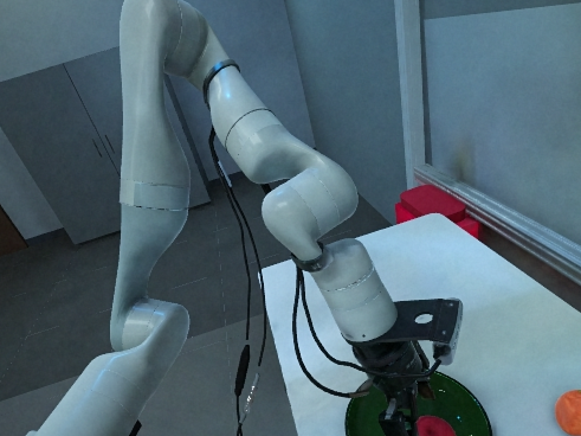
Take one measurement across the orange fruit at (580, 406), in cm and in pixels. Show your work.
Real span: about 6.4 cm
Edge pixels: (580, 390), (580, 435)
Apparent span = 435 - 390 = 45 px
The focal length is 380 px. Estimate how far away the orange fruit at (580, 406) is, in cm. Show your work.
Depth = focal length * real span / apparent span = 380 * 6.4 / 45 = 54.0 cm
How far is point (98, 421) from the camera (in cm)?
43.0
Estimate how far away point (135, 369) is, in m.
0.49
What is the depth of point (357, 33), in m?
1.86
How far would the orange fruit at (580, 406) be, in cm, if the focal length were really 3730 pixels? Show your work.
Depth = focal length * real span / apparent span = 3730 * 6.4 / 45 = 530.5 cm
